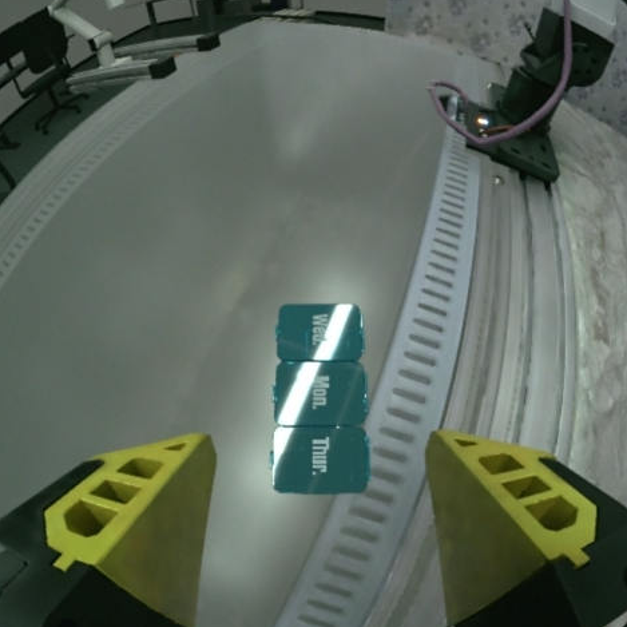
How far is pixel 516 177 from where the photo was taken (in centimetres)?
24.2

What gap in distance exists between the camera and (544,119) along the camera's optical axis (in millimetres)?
233

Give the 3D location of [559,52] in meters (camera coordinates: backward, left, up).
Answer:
(-0.160, -0.224, 0.236)

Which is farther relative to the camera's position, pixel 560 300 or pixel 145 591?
pixel 560 300

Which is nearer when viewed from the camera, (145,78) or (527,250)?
(527,250)

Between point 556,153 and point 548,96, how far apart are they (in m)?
0.08

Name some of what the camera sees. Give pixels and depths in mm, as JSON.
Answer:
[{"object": "teal pill organizer", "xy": [318, 419], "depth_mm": 129}]

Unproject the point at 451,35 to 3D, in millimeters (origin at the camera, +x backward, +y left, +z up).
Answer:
(-404, -259, 522)

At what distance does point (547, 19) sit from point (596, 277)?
0.849ft

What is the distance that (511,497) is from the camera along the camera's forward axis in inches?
1.98

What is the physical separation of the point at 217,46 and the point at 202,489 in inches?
24.58

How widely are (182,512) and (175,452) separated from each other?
0.055 feet

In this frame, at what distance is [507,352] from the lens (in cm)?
16.8

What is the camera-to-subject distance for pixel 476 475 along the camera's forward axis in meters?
0.06

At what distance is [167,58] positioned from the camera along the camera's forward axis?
33.6 cm

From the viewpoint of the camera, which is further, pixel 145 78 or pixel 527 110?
pixel 145 78

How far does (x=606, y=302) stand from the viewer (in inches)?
7.07

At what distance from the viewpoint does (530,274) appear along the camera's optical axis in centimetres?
20.2
